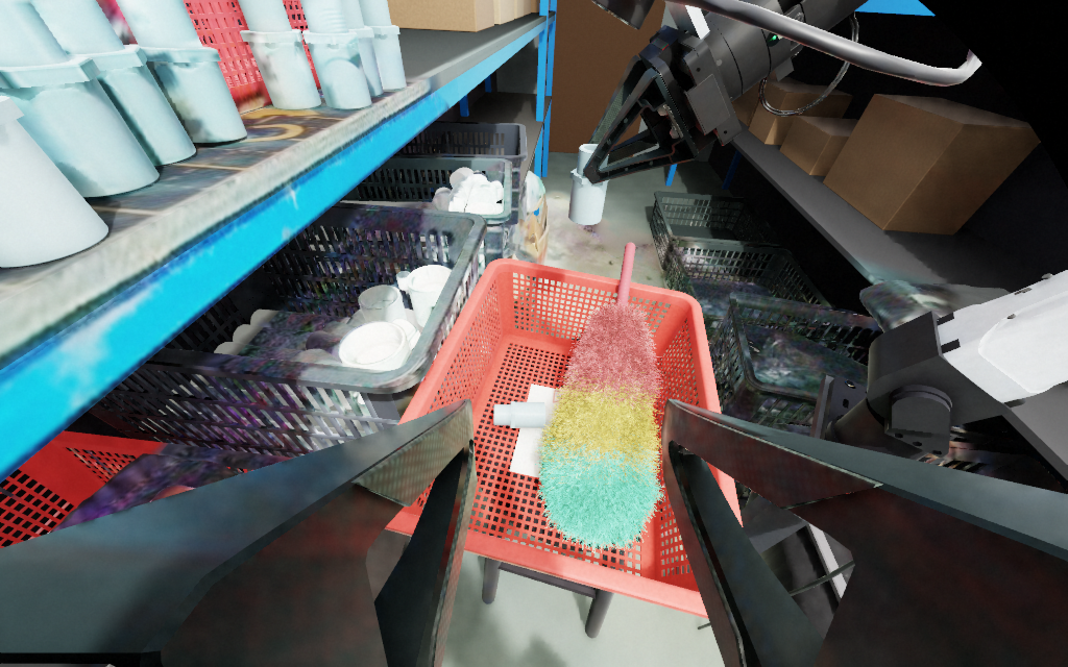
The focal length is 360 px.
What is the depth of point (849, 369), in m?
1.037
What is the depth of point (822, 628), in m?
0.567
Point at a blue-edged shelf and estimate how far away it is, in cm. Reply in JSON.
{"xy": [113, 352], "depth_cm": 13.0}
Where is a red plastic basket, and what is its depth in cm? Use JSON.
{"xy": [73, 474], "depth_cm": 42.1}
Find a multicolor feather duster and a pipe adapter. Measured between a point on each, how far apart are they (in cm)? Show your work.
Multicolor feather duster: pixel (597, 494), depth ≈ 31.5 cm
Pipe adapter: pixel (348, 71), depth ≈ 25.8 cm
Offset across the image ≈ 38.4 cm
Depth offset = 31.5 - 25.8 = 5.7 cm
Total distance = sqrt(offset across the image^2 + depth offset^2) = sqrt(38.4^2 + 5.7^2) = 38.8 cm
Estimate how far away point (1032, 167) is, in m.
0.935
